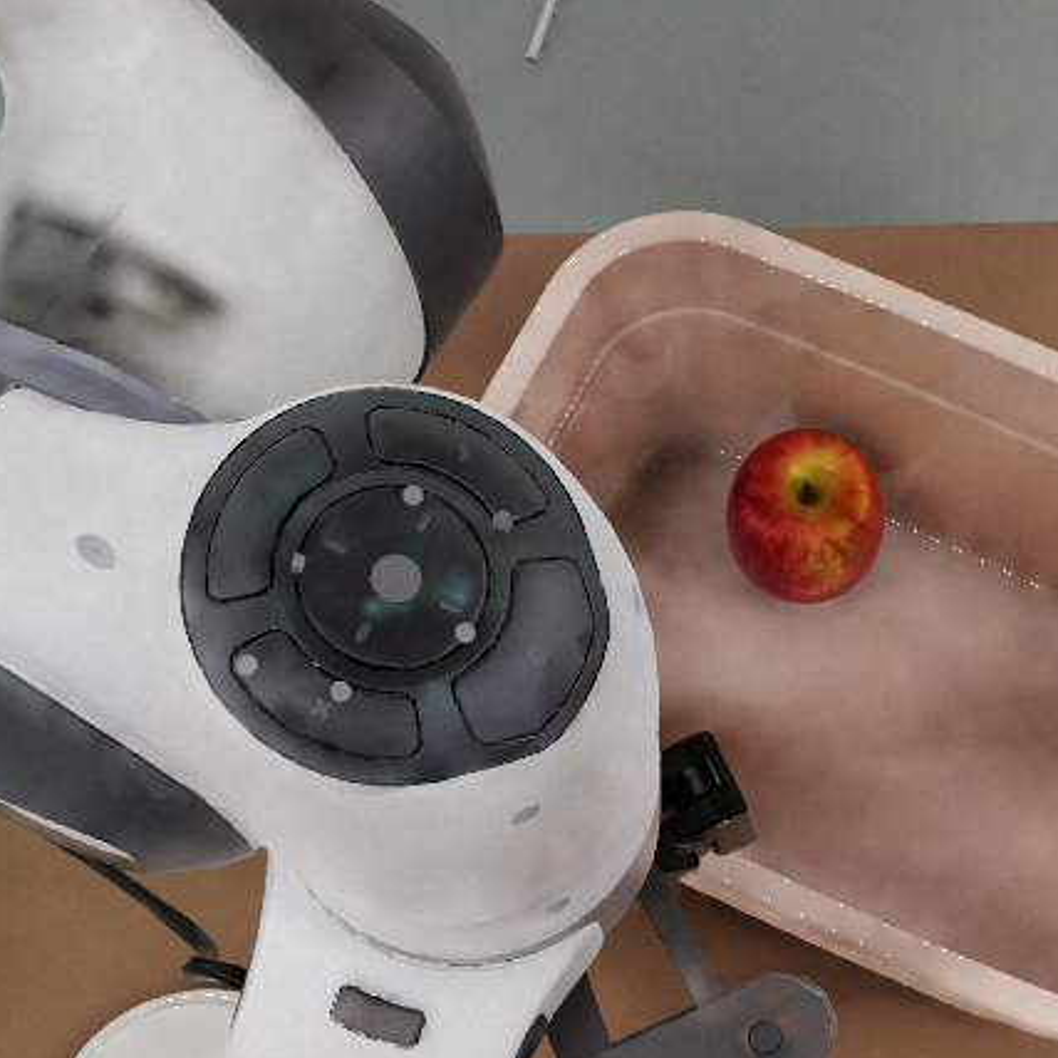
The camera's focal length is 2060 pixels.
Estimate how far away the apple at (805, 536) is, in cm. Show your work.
Physical size ≈ 7.3 cm
Endpoints: (805, 428), (805, 604)
Apparent size = 604 - 428 = 176 px
Depth = focal length * physical size / apparent size = 2060 * 7.3 / 176 = 85.4 cm
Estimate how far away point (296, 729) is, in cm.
33.8
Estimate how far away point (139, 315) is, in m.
0.386
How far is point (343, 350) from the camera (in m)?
0.411
